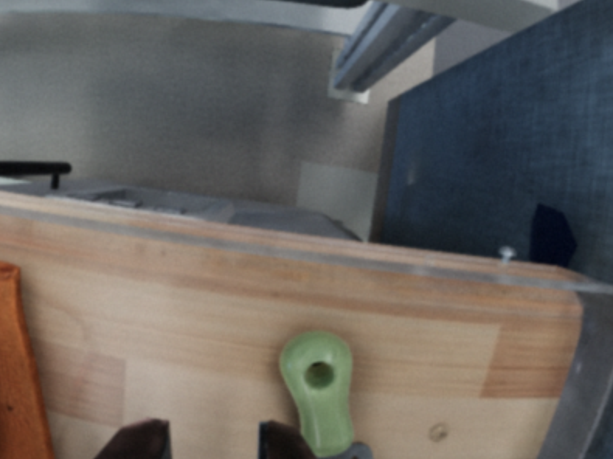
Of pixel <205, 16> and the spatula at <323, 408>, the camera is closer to the spatula at <323, 408>.
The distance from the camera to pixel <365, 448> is 160 millimeters.
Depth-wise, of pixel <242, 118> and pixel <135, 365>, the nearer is pixel <135, 365>.
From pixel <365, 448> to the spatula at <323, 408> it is 37 millimeters.
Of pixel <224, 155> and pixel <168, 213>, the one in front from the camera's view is pixel <168, 213>.
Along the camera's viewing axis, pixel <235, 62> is 632 millimeters out.
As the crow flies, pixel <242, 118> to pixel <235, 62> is 83 millimeters.
